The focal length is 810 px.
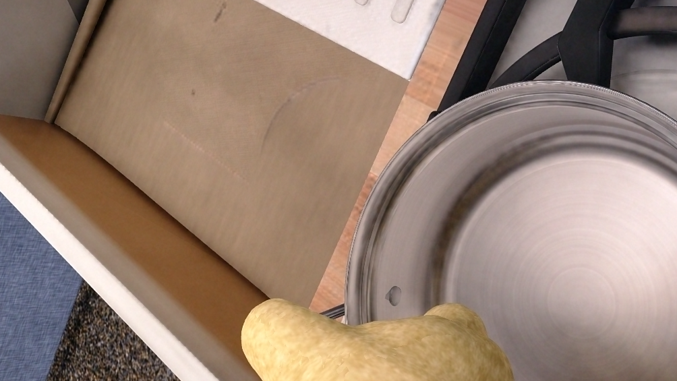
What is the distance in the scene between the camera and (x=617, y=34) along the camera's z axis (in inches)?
7.84

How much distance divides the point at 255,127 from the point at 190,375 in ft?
0.502

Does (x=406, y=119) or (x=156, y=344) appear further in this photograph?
(x=156, y=344)

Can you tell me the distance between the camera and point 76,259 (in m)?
0.404

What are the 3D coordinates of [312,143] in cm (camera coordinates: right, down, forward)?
(-1.3, -2.5, 42.1)

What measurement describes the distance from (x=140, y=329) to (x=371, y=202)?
0.204m

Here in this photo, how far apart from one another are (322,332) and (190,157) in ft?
1.164

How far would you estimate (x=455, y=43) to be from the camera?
0.856ft

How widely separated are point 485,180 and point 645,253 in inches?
1.78

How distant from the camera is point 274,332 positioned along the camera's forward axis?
0.450 feet

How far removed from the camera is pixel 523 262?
205mm

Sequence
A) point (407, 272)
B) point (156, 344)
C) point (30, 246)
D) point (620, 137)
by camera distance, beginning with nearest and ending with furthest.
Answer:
point (620, 137)
point (407, 272)
point (156, 344)
point (30, 246)

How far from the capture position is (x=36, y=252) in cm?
113.8

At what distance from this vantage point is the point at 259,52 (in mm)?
452

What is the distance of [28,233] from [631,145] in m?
1.050

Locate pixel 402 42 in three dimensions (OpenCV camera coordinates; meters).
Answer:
(0.022, -0.050, 0.274)

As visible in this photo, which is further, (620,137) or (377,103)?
(377,103)

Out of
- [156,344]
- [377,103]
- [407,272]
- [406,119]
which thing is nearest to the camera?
[407,272]

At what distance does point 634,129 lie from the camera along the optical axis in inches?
7.28

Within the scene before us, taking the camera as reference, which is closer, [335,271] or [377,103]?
[335,271]

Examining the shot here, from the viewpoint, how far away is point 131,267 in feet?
1.316

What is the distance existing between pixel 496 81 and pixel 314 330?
4.30 inches

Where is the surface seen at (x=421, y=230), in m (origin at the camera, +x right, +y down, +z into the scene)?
(0.022, 0.011, 0.214)
